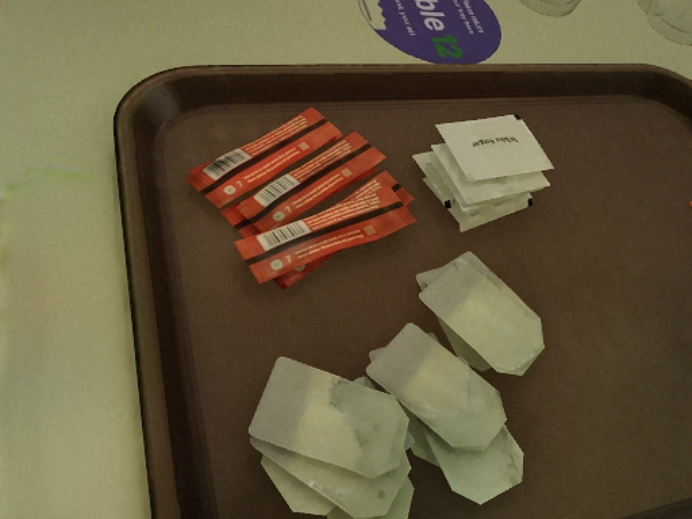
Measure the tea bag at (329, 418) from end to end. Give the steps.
Physical span ≈ 6.1 cm
Endpoints: (262, 394), (403, 445)
Apparent span = √((403 − 262)² + (445 − 394)²) = 150 px
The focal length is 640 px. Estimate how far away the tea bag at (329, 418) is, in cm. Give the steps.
Depth = focal length × physical span / apparent span = 640 × 6.1 / 150 = 26.0 cm
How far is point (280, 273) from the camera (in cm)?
30.3
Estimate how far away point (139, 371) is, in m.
0.259
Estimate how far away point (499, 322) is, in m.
0.313
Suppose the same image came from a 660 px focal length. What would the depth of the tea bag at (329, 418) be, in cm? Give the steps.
Depth = focal length × physical span / apparent span = 660 × 6.1 / 150 = 26.8 cm
